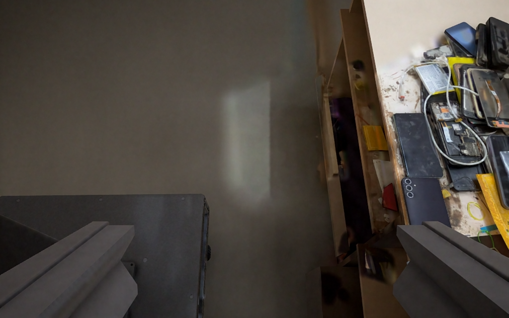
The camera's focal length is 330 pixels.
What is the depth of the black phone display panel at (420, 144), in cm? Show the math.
Real span ≈ 7.4 cm
Opposite edges: (399, 150), (433, 142)
Span in the image = √((433 − 399)² + (150 − 142)²) = 35 px
Distance from the camera = focal length × real span ÷ span in the image = 330 × 7.4 ÷ 35 = 69.8 cm
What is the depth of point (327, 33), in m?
1.850
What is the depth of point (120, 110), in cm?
162.7
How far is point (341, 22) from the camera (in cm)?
112.1
